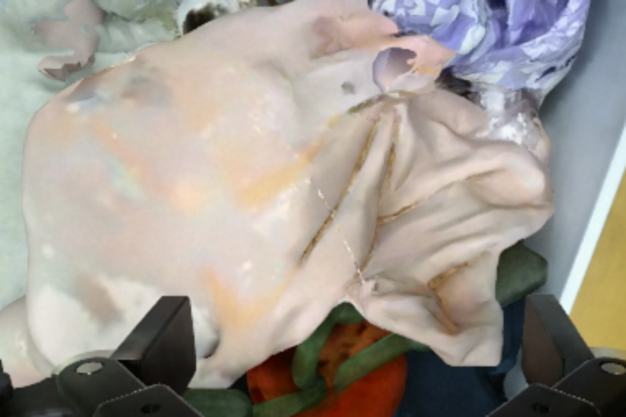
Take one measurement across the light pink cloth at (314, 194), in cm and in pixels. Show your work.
Physical size ≈ 21.3 cm
Opposite edges: (21, 194), (552, 194)
Size in the image = 552 - 21 = 531 px
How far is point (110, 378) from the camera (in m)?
0.123
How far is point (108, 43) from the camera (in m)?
0.292
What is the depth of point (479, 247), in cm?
23.9
